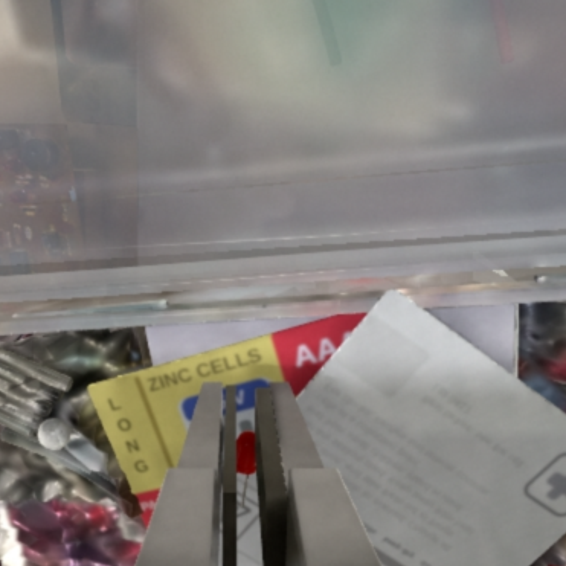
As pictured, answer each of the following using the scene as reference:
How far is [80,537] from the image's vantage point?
0.572 ft

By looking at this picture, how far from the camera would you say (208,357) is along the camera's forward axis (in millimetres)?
149

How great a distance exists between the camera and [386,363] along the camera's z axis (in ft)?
0.464

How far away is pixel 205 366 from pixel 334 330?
35mm

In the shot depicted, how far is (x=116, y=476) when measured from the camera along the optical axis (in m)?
0.158

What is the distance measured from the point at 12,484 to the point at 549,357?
15.7cm

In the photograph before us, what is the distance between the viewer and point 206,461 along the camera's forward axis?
87mm

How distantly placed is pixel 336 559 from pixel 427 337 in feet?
0.281

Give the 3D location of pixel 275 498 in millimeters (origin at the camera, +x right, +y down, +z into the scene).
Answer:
(-1, 30, 79)

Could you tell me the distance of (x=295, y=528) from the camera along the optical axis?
2.70 inches

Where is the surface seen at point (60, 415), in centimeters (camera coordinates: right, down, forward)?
(-6.1, 3.7, 15.3)

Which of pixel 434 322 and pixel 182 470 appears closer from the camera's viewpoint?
pixel 182 470

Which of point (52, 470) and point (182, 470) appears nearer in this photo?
point (182, 470)

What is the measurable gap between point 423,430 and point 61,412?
96 mm

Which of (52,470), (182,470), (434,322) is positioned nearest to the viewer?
(182,470)

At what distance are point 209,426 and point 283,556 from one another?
0.027 meters

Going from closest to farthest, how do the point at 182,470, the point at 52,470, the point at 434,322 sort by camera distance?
the point at 182,470 → the point at 434,322 → the point at 52,470

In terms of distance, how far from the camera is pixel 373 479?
0.151 metres

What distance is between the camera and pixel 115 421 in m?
0.156

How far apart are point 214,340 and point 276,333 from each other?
0.017m

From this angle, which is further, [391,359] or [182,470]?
[391,359]

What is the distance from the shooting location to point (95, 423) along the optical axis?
0.155 metres

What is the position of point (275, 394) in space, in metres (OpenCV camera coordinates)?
(-0.002, 0.022, 0.114)
